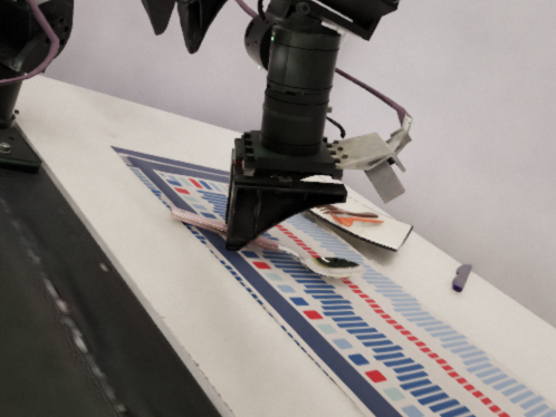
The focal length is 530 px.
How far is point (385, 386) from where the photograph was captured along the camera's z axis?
1.354ft

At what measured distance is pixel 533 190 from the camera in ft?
3.054

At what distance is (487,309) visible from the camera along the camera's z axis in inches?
29.84

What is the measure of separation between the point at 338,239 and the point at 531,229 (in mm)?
410

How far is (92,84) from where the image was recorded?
2.986 ft

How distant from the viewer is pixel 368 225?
0.827 meters

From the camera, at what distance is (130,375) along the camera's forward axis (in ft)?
0.975

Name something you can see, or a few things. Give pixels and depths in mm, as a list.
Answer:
- spoon (327, 270): 569 mm

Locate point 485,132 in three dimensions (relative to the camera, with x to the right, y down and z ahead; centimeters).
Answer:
(38.1, -14.2, 99.3)

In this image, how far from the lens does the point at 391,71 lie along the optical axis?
3.716 ft

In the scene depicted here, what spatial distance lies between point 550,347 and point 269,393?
1.792 ft

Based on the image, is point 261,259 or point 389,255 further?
point 389,255

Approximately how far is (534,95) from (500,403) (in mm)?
639

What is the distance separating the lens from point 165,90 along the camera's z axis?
3.329 ft

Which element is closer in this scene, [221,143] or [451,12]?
[221,143]

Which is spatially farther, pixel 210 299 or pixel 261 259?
pixel 261 259

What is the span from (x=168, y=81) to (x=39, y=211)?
0.646 metres

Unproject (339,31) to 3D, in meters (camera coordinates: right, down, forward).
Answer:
(0.139, -0.399, 1.184)
